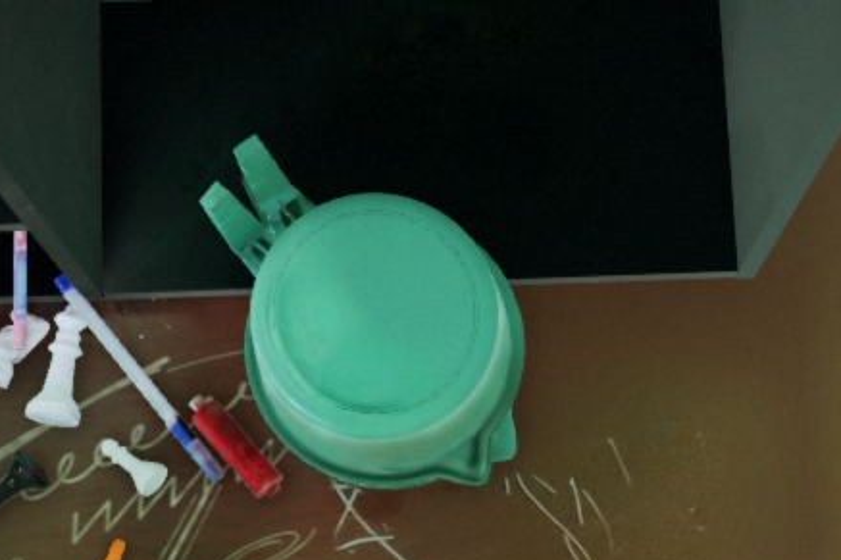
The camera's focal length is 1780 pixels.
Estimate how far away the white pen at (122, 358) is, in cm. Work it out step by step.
Physical span ≈ 11.1 cm
Opposite edges: (56, 277), (186, 436)
Span in the image = √((186 - 56)² + (436 - 277)²) = 205 px
Distance = focal length × physical span / span in the image = 1780 × 11.1 / 205 = 96.4 cm
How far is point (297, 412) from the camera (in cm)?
80.1
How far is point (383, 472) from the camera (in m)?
0.922
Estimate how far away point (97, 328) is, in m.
0.962
